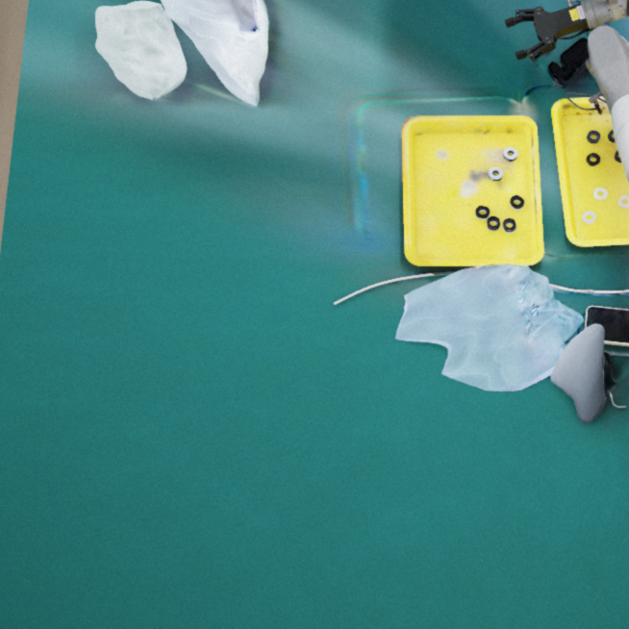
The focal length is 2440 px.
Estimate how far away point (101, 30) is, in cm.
469.9
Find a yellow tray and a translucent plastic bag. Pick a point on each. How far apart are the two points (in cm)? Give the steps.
Yellow tray: pixel (442, 202), depth ≈ 463.1 cm
Translucent plastic bag: pixel (501, 329), depth ≈ 447.9 cm
Offset in the image plane ≈ 26.4 cm
Depth offset = 463.1 - 447.9 = 15.2 cm
Total distance = √(offset in the image plane² + depth offset²) = √(26.4² + 15.2²) = 30.5 cm
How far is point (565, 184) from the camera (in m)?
4.628
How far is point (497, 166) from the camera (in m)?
4.675
